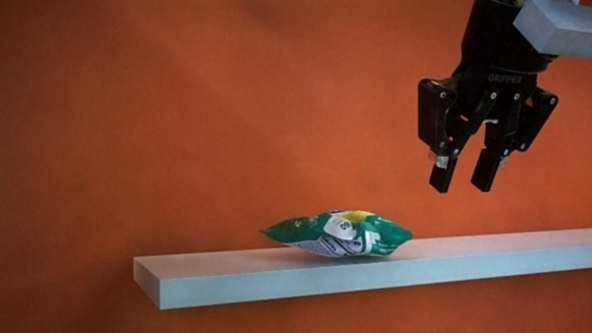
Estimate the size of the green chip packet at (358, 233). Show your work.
Physical span: about 17.5 cm
Endpoints: (262, 233), (412, 233)
Span in the image = 412 - 262 = 150 px
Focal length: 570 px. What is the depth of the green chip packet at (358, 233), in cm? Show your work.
Distance = focal length * physical span / span in the image = 570 * 17.5 / 150 = 66.5 cm
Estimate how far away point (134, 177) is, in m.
0.692
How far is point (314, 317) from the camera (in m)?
0.783
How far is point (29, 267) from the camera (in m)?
0.650
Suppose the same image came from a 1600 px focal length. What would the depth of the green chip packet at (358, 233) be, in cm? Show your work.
Distance = focal length * physical span / span in the image = 1600 * 17.5 / 150 = 186.7 cm
